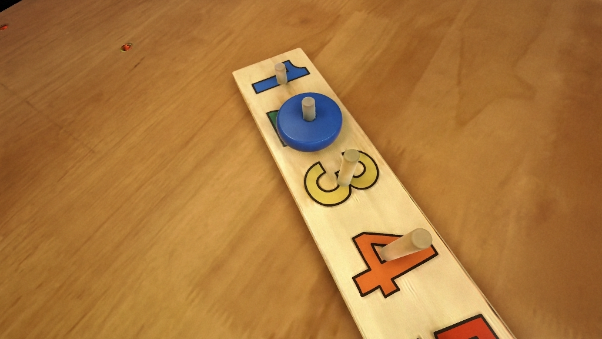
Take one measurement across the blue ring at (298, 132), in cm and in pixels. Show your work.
Real size ≈ 3.7 cm
Opposite edges: (276, 122), (342, 122)
Size in the image = 342 - 276 = 66 px
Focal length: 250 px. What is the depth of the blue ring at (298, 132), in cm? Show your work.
Distance from the camera = focal length · real size / size in the image = 250 · 3.7 / 66 = 14.0 cm
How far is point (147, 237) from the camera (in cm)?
13.7
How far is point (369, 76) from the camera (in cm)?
18.4
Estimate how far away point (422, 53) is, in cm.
19.2
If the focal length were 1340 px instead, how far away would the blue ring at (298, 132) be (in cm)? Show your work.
Distance from the camera = focal length · real size / size in the image = 1340 · 3.7 / 66 = 75.1 cm
